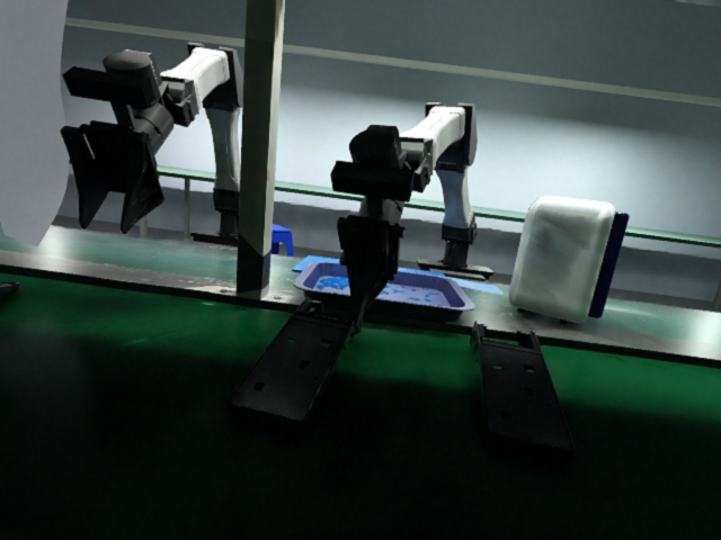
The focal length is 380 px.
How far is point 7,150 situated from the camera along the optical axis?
22.15 inches

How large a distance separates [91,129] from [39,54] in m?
0.169

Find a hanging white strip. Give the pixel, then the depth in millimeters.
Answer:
(8,167), 565 millimeters

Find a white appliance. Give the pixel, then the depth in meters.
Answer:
[562, 231], 0.618 meters

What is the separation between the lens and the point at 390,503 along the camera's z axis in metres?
0.279

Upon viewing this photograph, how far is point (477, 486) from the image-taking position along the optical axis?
302mm

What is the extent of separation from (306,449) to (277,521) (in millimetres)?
69

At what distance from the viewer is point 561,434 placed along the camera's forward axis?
353 mm

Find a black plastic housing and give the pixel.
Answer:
[285,380]

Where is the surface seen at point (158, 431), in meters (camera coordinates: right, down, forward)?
(-0.168, 0.134, 0.325)

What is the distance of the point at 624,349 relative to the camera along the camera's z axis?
1.912 ft

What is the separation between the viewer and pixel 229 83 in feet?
2.722

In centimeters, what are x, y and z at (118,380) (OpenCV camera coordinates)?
(-23.8, 10.9, 38.6)

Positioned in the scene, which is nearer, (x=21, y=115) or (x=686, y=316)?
(x=21, y=115)

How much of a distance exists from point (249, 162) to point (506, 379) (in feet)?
1.437

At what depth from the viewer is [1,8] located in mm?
544

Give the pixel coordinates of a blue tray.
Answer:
(445, 299)

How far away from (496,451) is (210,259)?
0.667 metres

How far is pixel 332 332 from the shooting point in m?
0.454

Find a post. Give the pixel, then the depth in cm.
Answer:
(254,210), 56.6 cm

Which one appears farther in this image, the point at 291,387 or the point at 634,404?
the point at 634,404

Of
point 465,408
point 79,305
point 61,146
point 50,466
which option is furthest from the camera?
point 61,146
